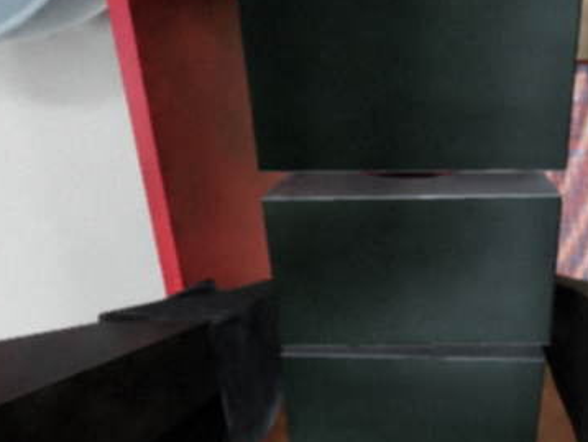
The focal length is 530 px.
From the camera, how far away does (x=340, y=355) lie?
0.071 meters

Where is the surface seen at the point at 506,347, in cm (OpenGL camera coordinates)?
(2.9, -1.8, -6.7)

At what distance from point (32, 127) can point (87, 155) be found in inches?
0.88

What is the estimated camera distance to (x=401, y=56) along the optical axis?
0.184 ft

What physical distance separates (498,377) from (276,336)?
32 millimetres

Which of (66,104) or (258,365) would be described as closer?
(258,365)

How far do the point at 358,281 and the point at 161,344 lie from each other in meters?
0.024

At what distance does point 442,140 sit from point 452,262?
1.5 centimetres

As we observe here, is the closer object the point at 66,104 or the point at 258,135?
the point at 258,135

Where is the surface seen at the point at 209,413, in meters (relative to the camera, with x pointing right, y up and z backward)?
(-0.010, -0.024, -0.070)

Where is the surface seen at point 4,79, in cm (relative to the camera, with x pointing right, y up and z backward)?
(-9.8, 5.0, -22.2)

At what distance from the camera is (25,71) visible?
218 millimetres

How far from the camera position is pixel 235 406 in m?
0.067

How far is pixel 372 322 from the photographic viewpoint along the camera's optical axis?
6.8cm

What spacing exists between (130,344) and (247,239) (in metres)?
0.082

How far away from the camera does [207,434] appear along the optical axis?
0.067m

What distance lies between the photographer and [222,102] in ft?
0.398

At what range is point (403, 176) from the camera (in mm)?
69

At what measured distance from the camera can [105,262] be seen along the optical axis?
0.236 meters
